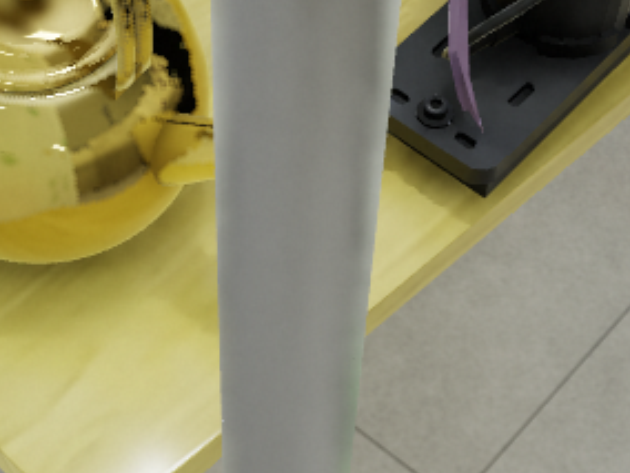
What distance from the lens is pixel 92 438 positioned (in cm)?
63.5

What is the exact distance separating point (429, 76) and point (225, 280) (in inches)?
18.10

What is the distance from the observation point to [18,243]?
639 mm

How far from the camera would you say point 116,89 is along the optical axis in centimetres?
61.3

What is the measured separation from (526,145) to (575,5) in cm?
6.0

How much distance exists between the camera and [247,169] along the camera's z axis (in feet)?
0.745

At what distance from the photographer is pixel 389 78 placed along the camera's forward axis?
21.9cm

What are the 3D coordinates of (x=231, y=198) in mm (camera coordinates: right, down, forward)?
(-11, -5, 236)

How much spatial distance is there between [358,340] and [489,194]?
1.450 feet

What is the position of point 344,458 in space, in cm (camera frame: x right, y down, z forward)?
(0.5, 3.9, 30.1)

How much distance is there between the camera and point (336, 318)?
0.256 meters

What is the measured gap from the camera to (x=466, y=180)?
27.02 inches

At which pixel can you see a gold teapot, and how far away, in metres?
[67, 189], 0.621 metres

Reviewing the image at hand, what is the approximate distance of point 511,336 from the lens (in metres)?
1.538
